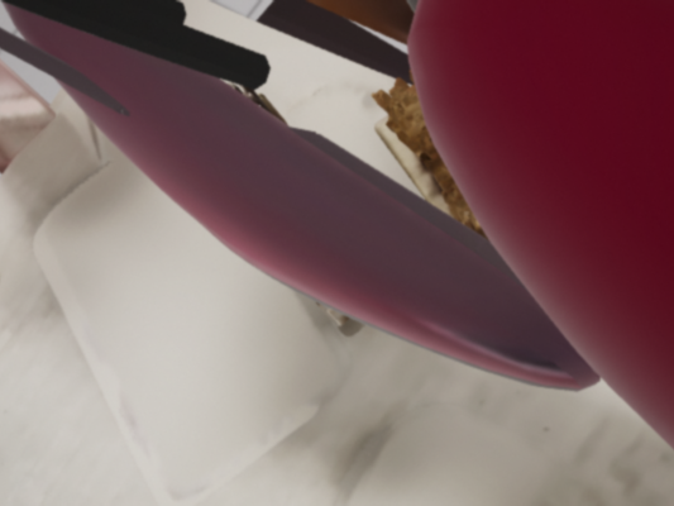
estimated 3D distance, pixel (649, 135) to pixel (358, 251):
10.4 cm.
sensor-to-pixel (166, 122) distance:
25.2 cm.
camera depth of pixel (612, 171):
15.1 cm.
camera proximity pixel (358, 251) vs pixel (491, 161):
Pixel (491, 161).
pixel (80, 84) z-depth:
26.3 cm.
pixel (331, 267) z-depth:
25.4 cm.
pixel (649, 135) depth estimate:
14.6 cm.
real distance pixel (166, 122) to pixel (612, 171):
11.9 cm.
